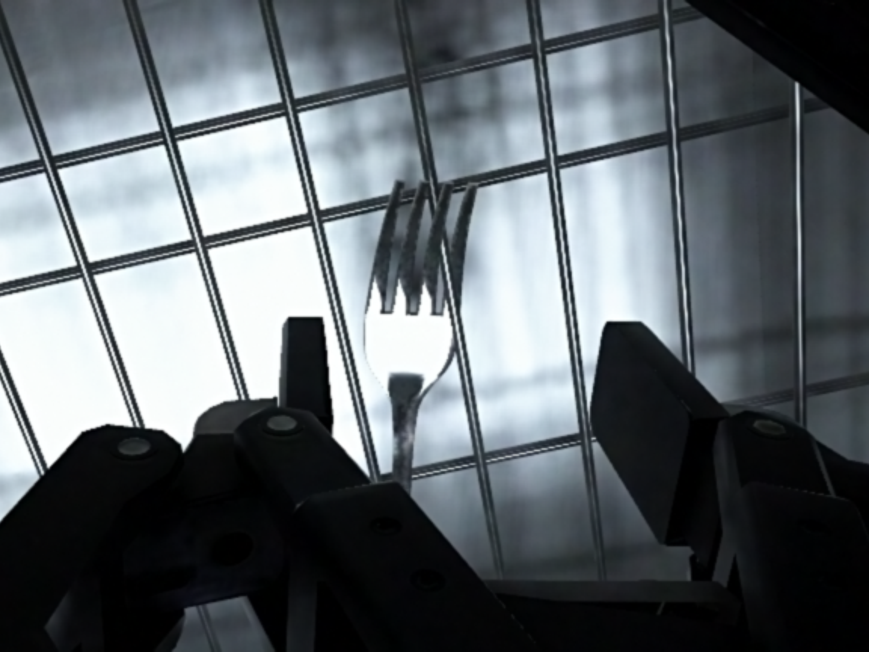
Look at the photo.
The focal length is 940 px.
Find the left/right offset of pixel 771,206 relative to the tips of the gripper. (in mm)
94 mm right
Tell me the sideways distance I'd have to cover to line up with pixel 673,142. (in mm)
55 mm right
Suppose you drive the end effector forward by 27 mm. Would you still come up short of the fork? (yes/no)
yes
